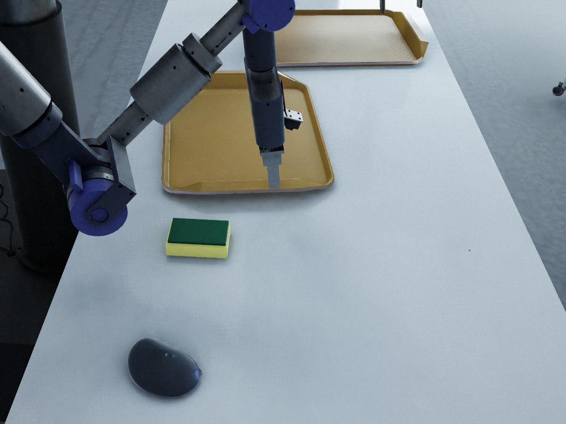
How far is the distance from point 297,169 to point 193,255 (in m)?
0.30

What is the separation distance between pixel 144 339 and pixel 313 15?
1.18 metres

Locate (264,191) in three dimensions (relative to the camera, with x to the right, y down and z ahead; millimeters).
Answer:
(-32, -36, 1175)

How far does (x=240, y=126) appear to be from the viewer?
1379mm

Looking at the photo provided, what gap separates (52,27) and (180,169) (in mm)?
336

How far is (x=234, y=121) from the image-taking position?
139.5cm

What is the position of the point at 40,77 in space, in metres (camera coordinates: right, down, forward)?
(-0.440, -0.245, 1.243)

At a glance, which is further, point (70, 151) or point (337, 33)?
point (337, 33)

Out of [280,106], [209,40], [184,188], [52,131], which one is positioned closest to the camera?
[52,131]

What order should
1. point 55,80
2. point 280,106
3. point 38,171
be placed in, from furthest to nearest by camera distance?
point 38,171, point 55,80, point 280,106

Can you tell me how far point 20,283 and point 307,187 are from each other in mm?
718

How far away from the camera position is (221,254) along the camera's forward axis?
3.524 feet

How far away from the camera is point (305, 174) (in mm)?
1262

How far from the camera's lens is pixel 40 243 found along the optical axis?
1484 millimetres

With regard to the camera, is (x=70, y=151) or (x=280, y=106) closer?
(x=70, y=151)

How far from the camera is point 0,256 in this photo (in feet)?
5.11

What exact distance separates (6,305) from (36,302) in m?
0.06

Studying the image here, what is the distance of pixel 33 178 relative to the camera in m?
1.37

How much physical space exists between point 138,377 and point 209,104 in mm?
719

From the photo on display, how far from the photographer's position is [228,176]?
4.091 ft

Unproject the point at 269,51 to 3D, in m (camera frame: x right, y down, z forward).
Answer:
(-0.020, -0.236, 1.005)

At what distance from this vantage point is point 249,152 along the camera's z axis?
131.0cm

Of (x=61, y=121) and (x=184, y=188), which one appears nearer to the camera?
(x=61, y=121)
